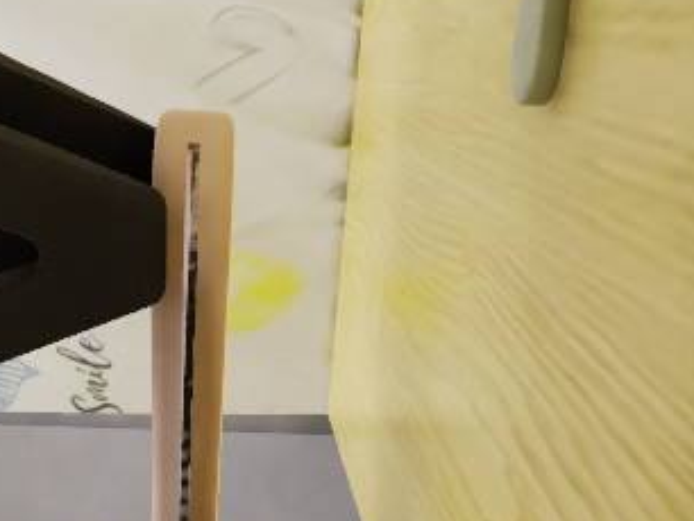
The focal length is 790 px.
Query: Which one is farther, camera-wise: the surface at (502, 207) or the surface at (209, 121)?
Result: the surface at (502, 207)
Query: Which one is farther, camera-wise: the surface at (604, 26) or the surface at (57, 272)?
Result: the surface at (604, 26)
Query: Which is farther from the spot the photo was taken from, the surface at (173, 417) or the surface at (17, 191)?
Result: the surface at (173, 417)
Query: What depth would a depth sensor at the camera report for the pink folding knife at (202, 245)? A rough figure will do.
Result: approx. 4 in
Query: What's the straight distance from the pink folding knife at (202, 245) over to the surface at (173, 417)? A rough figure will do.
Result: approx. 1 in
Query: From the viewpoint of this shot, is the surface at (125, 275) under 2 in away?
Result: no
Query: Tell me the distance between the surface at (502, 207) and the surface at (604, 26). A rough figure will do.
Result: approx. 4 in
